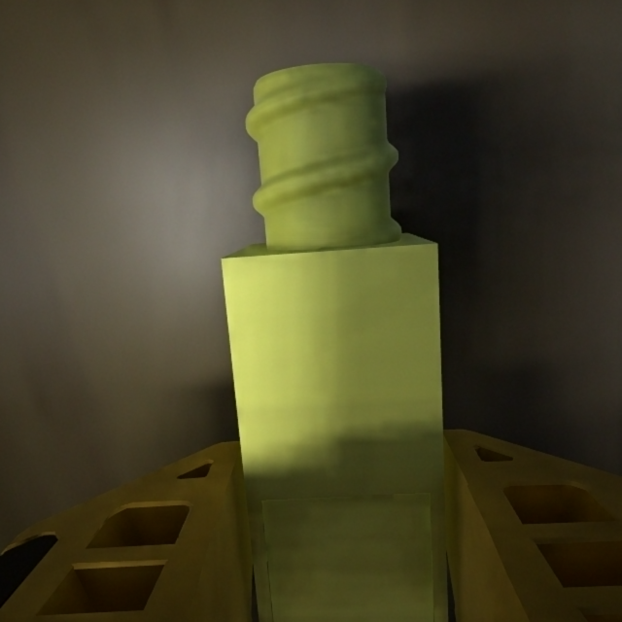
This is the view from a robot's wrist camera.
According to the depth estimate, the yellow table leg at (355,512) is 81 mm from the camera.
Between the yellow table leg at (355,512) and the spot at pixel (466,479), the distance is 18 mm.
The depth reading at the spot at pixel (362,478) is 79 mm.
